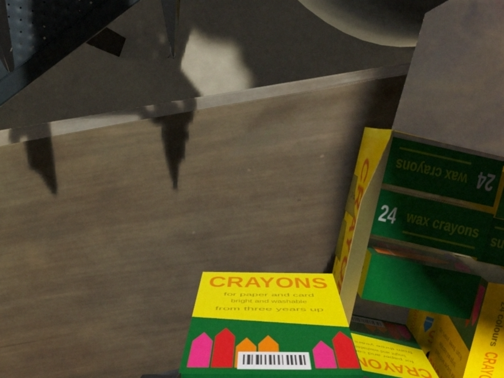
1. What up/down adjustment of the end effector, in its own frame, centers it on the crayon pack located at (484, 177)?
up 8.7 centimeters
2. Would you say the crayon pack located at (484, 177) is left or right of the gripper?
right
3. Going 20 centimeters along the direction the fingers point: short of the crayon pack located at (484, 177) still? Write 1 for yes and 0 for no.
0
